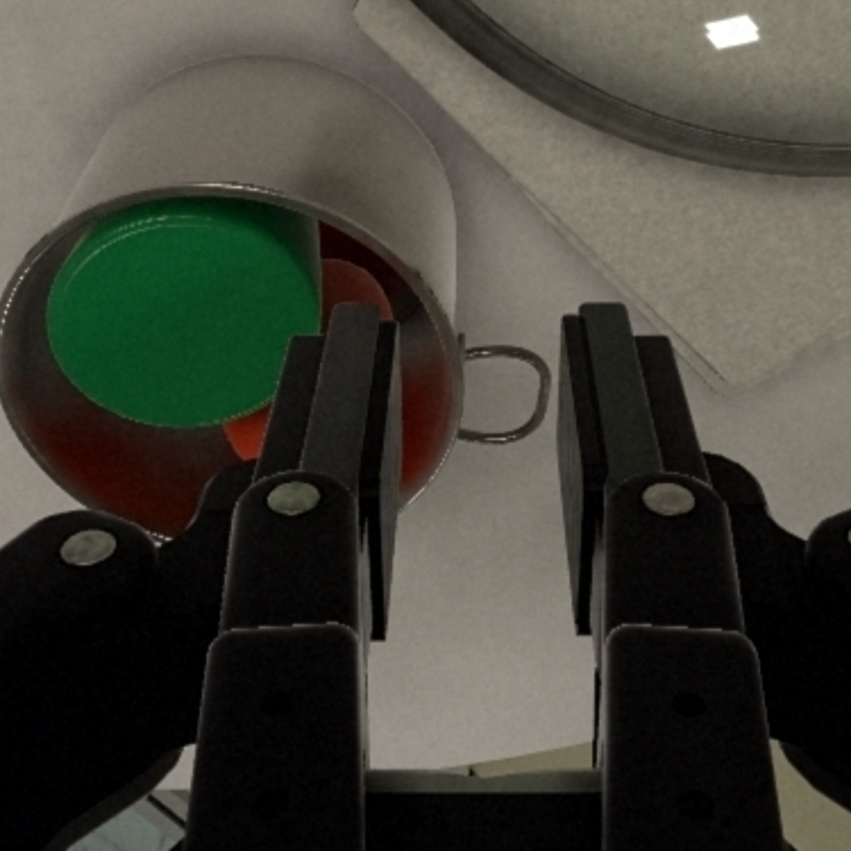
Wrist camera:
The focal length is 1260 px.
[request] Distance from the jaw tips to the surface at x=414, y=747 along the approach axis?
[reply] 0.151 meters or so.
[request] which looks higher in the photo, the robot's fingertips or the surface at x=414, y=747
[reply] In the photo, the robot's fingertips appear higher than the surface at x=414, y=747.
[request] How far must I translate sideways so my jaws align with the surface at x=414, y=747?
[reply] 0.020 meters left or so.
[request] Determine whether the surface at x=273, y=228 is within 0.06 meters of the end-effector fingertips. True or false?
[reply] False.
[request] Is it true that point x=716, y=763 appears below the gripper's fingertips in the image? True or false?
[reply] True.
